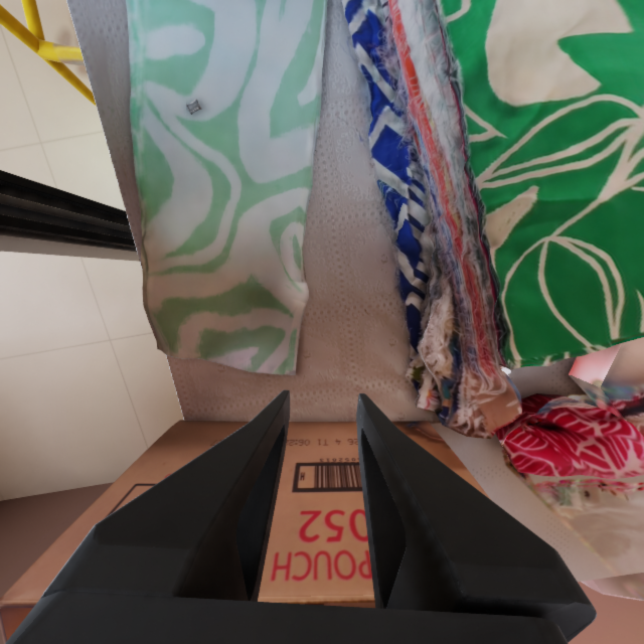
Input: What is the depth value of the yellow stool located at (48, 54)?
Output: About 64.7cm.
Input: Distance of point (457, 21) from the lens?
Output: About 20.8cm.
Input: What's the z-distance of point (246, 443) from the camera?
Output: About 6.6cm.
